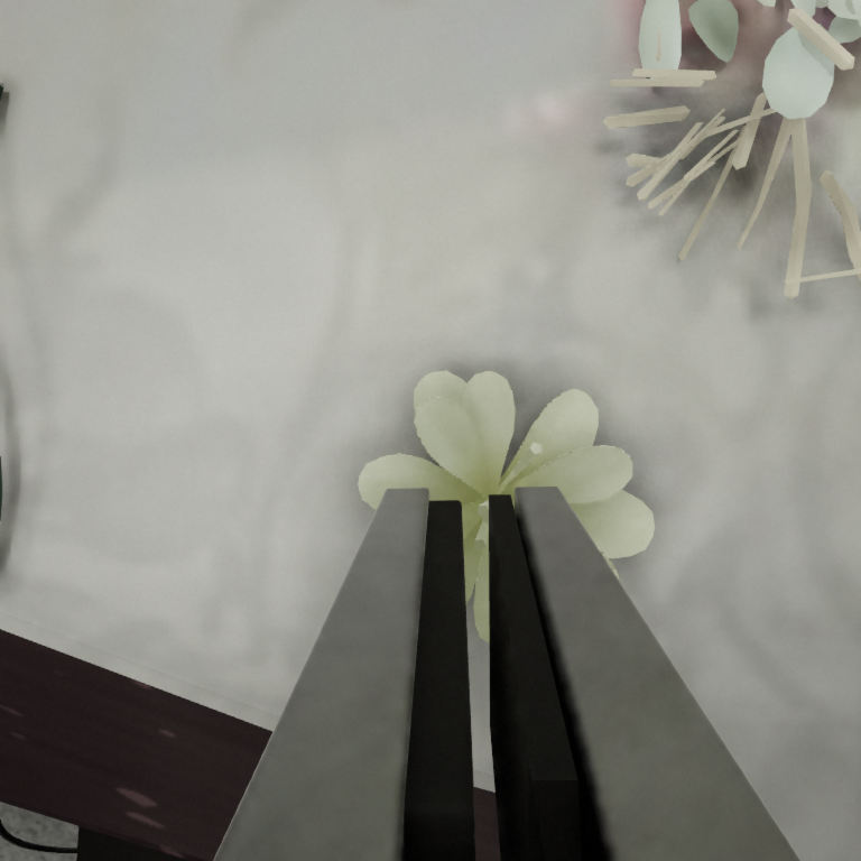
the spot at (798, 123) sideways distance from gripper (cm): right by 3
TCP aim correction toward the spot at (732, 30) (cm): right by 3 / up by 6
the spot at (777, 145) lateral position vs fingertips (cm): right by 3
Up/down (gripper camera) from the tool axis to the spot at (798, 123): up
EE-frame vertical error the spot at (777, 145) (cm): up by 4
